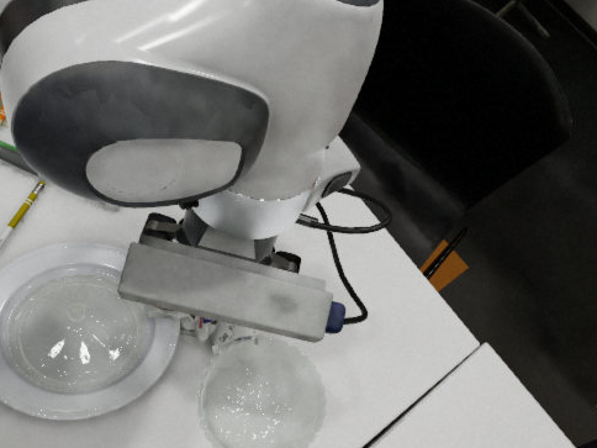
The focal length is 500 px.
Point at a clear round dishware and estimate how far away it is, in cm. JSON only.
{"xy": [64, 337], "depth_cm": 46.1}
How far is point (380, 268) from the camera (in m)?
0.67
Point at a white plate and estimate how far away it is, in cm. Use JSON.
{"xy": [70, 406], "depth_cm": 46.0}
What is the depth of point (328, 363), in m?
0.58
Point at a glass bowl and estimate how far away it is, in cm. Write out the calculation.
Pixel: (249, 406)
Opposite edges: (196, 401), (326, 401)
Apparent size = 326 - 196 = 130 px
Real size: about 12.5 cm
Distance = focal length * real size / apparent size = 500 * 12.5 / 130 = 48.1 cm
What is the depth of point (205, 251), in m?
0.33
